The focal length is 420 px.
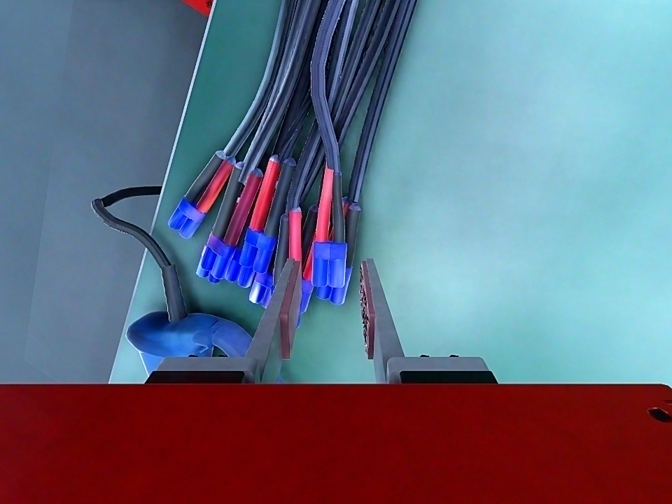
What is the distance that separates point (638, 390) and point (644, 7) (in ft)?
0.522

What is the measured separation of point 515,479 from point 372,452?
0.082ft

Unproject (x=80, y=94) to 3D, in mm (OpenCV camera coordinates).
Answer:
(-700, -434, 1158)

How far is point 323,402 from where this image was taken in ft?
0.299

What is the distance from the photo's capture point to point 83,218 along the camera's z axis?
4.289 ft

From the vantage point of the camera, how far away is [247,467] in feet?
0.247

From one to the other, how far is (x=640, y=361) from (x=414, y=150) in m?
0.159

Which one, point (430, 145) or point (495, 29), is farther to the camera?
point (430, 145)

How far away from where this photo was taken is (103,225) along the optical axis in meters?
1.293

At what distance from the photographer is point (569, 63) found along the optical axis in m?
0.181

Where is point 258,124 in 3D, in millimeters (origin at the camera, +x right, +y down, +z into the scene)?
(-43, -71, 233)

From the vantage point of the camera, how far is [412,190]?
0.220 metres

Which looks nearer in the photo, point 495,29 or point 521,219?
point 495,29

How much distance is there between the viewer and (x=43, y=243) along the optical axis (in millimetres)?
1399

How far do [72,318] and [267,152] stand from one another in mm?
1555

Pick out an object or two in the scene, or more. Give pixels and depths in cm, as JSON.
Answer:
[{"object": "grey cable", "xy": [323, 115], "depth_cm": 20.8}, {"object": "connector cable", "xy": [337, 250], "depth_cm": 22.4}, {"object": "heat gun cord", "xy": [98, 204], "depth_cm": 27.5}]

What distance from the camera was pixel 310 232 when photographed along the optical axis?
0.780 ft

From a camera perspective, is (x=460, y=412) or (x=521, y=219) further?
(x=521, y=219)
